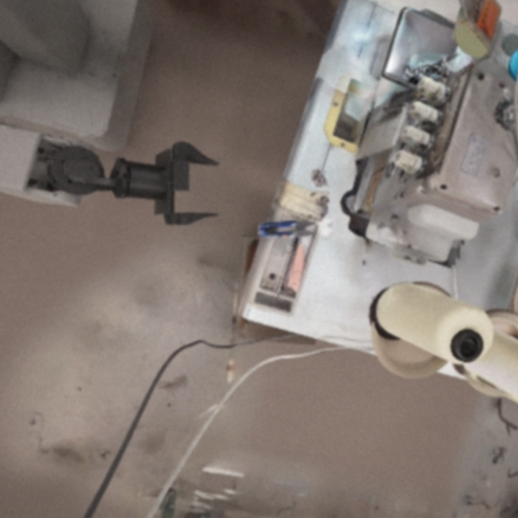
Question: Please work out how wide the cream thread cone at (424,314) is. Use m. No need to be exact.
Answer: 0.06

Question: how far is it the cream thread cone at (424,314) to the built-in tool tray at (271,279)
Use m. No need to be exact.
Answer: 0.34

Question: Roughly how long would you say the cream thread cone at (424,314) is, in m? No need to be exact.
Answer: 0.14

